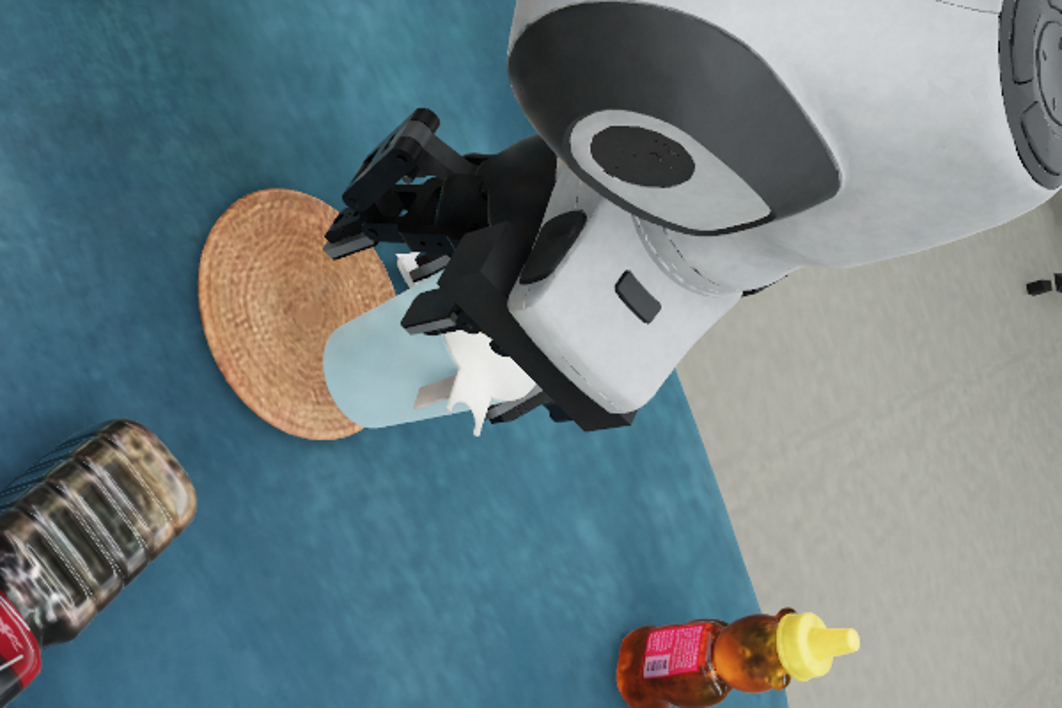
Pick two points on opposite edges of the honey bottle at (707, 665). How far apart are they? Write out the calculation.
Actual size ≈ 5.6 cm
Opposite edges: (702, 619), (713, 705)
Size in the image = sqrt((713 - 702)^2 + (705 - 619)^2) = 87 px
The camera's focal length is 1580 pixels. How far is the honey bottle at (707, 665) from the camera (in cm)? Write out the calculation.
Distance = focal length * actual size / size in the image = 1580 * 5.6 / 87 = 101.7 cm
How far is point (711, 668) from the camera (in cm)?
102.2
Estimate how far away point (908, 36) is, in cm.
45.8
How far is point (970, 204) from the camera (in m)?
0.485
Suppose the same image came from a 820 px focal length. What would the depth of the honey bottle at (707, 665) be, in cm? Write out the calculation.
Distance = focal length * actual size / size in the image = 820 * 5.6 / 87 = 52.8 cm
